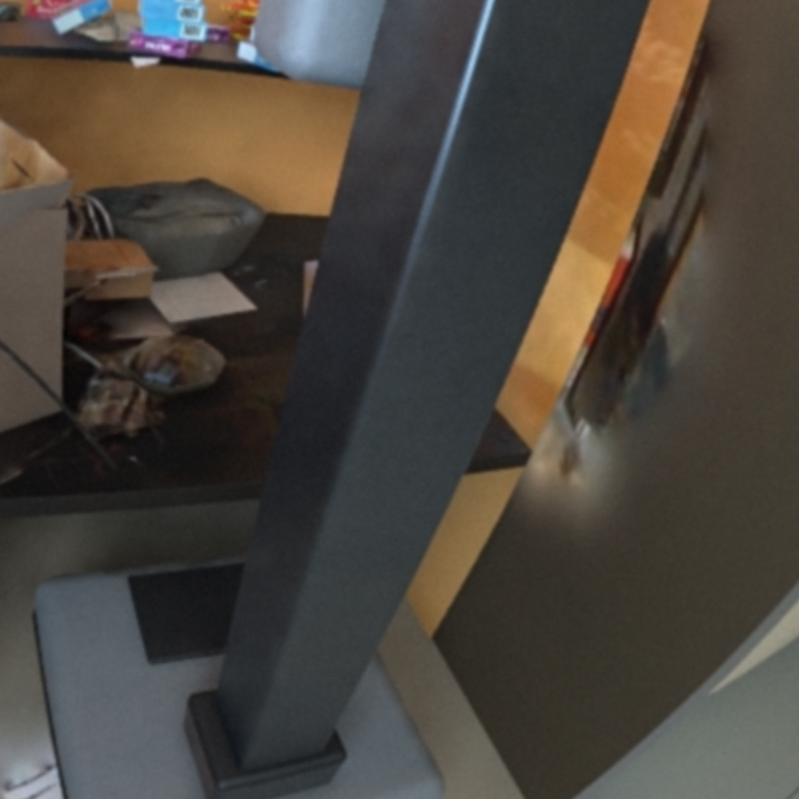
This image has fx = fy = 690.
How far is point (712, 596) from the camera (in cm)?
67.9
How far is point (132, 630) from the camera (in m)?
0.868
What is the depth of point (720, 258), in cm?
67.2
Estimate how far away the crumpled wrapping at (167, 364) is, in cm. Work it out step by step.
Actual size ≈ 12.6 cm
Endpoints: (127, 371), (221, 356)
Apparent size = sqrt((221 - 127)^2 + (371 - 356)^2) = 95 px
Depth = focal length * actual size / apparent size = 690 * 12.6 / 95 = 91.5 cm
